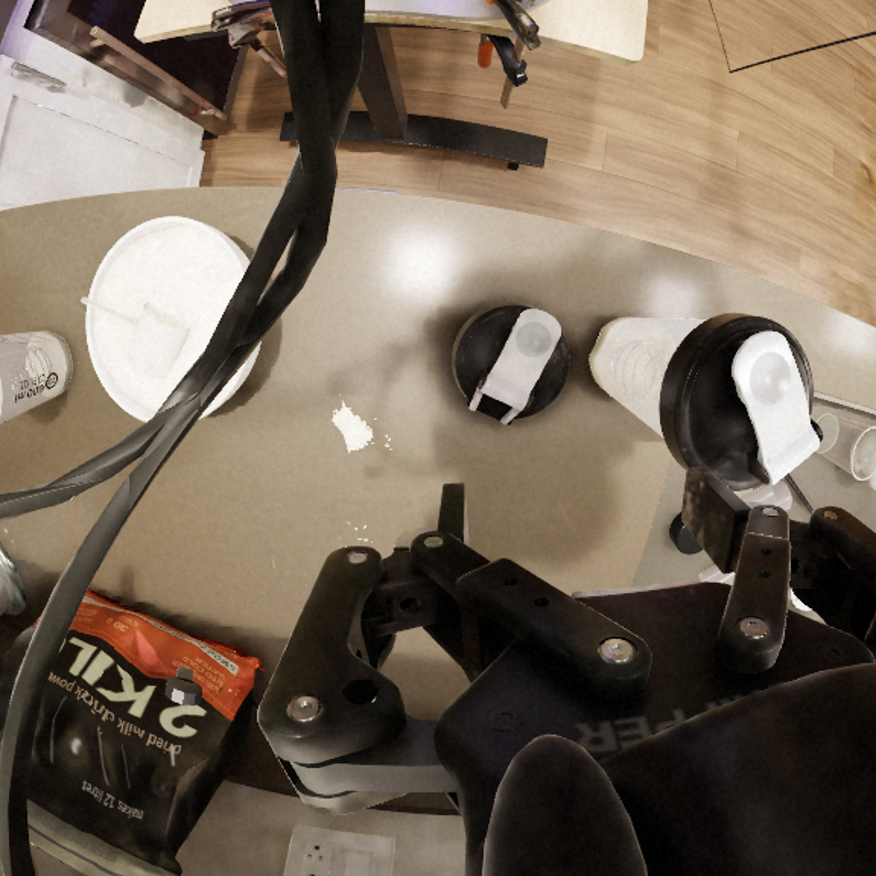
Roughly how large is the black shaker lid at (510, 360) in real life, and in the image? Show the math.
Real size ~ 9.5 cm
Edge pixels: (487, 305), (533, 414)
Apparent size = sqrt((533 - 487)**2 + (414 - 305)**2) = 118 px
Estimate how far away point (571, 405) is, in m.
0.41
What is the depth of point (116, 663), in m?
0.35
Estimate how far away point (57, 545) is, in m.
0.42
